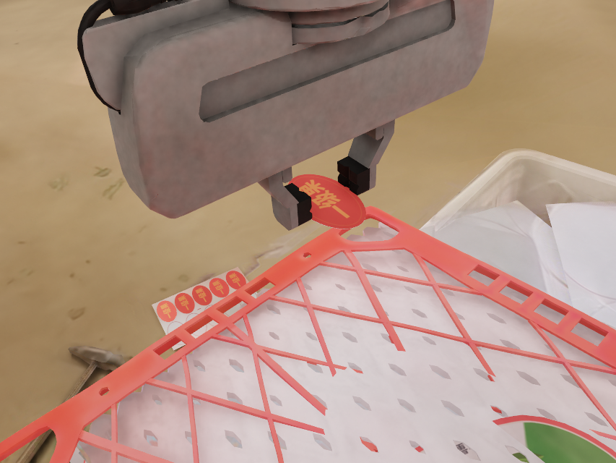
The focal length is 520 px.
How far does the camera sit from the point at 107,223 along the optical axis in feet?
3.908

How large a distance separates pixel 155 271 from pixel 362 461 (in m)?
0.873

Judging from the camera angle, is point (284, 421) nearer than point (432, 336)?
Yes

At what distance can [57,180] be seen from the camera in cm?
136.7

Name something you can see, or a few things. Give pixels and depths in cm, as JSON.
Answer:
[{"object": "red plastic lattice crate lid", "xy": [92, 402], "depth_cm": 27.3}, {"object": "white perforated sheet", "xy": [476, 397], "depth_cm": 26.1}]

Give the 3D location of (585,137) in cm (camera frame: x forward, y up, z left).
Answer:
(129.1, 22.8, -67.6)

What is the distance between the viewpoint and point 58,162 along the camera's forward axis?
1445 mm

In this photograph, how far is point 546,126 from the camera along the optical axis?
1.349 metres

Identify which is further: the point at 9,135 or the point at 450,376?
the point at 9,135

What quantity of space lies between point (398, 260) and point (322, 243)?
0.053 meters

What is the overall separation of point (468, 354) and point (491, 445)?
0.175ft

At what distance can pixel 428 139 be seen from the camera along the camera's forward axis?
53.25 inches

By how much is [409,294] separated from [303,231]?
78.4cm

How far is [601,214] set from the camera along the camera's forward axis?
23.34 inches

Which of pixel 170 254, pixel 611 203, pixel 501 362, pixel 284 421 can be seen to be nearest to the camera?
pixel 284 421

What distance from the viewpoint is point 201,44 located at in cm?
18.7

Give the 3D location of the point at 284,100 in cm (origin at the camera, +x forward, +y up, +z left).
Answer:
(22.3, 5.6, 1.0)

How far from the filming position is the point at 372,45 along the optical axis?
24.1 cm
